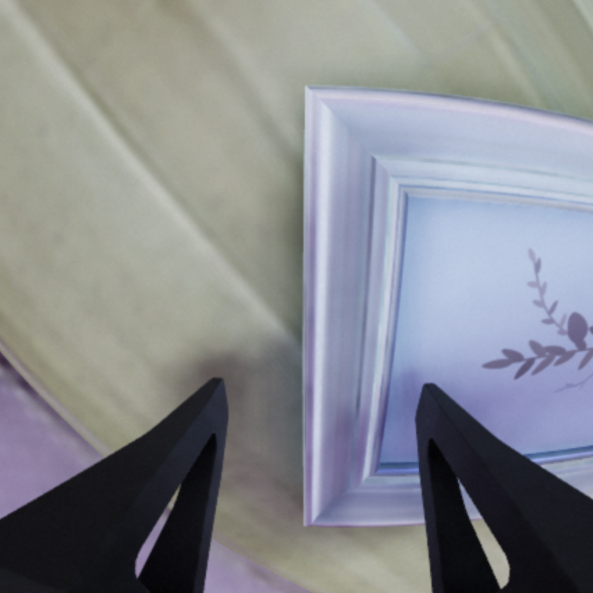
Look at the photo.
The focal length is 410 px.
### According to the camera on the gripper, do we move up or down to point at pixel <205, 173>?
up

### According to the camera on the gripper, do we move up or down to point at pixel <351, 6>?
up

### According to the camera on the gripper, do we move up or down to point at pixel <145, 4>?
up

### If the gripper were to line up with pixel <145, 4>, would it shift left or right?
left

### Tell me the sideways distance I'd have to cover to line up with pixel <351, 6>. Report lengths in millimeters.
7 to the right

### what's the side-to-side gap from the fingers to pixel <205, 173>
Report lengths in millimeters.
34 to the left

### How far in the gripper's pointing direction does pixel <351, 6> lie beyond the fingertips? Report lengths in millimeters. Leave out the unit.
41

